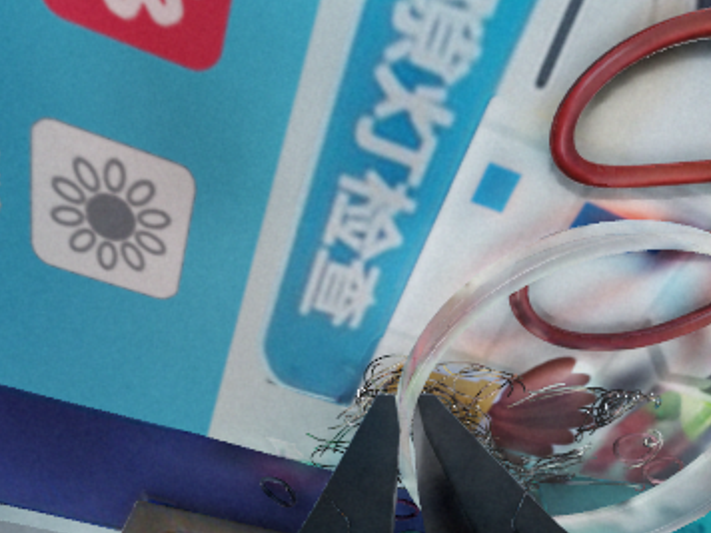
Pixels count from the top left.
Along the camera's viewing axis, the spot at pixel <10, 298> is 6.5 in out.
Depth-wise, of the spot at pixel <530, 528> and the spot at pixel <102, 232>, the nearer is the spot at pixel <530, 528>.
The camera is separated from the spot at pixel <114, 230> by 6.1 in.
